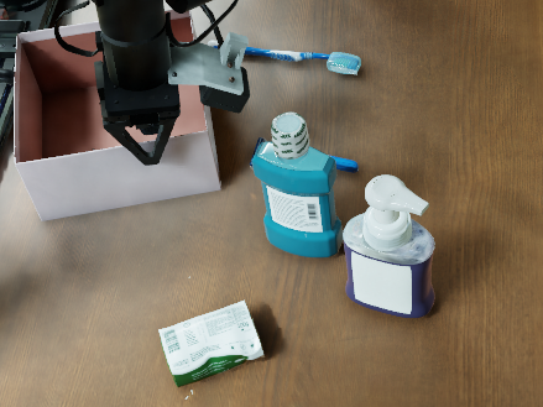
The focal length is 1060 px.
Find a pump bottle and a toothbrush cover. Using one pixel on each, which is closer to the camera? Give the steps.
Pump bottle: pixel (386, 278), depth ≈ 95.8 cm
Toothbrush cover: pixel (340, 66), depth ≈ 120.6 cm
Compare the depths: 95.8 < 120.6
Answer: pump bottle
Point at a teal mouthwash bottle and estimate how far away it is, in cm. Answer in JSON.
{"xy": [314, 227], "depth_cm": 101.7}
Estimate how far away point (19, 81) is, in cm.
111.2
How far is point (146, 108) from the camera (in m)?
0.939
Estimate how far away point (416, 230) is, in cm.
94.1
